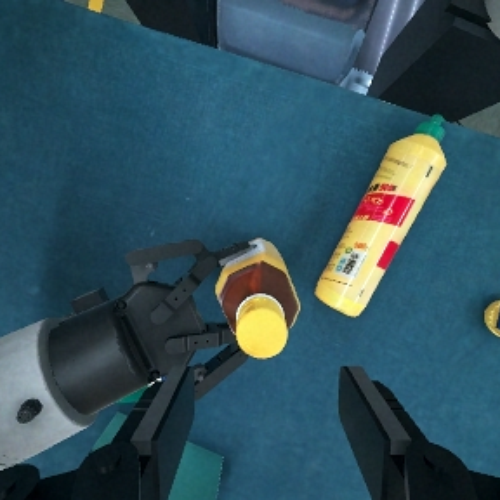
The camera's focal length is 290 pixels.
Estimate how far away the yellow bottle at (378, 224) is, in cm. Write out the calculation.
Real size ~ 20.2 cm
Edge pixels: (331, 307), (429, 135)
Apparent size = sqrt((429 - 331)**2 + (307 - 135)**2) = 198 px
Distance = focal length * real size / apparent size = 290 * 20.2 / 198 = 29.6 cm
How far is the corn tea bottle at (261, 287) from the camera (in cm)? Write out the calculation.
Real size ~ 5.1 cm
Edge pixels: (220, 303), (289, 277)
Apparent size = sqrt((289 - 220)**2 + (303 - 277)**2) = 74 px
Distance = focal length * real size / apparent size = 290 * 5.1 / 74 = 20.0 cm
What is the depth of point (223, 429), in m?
0.39
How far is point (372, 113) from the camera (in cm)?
33.4
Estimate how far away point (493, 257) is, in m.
0.36
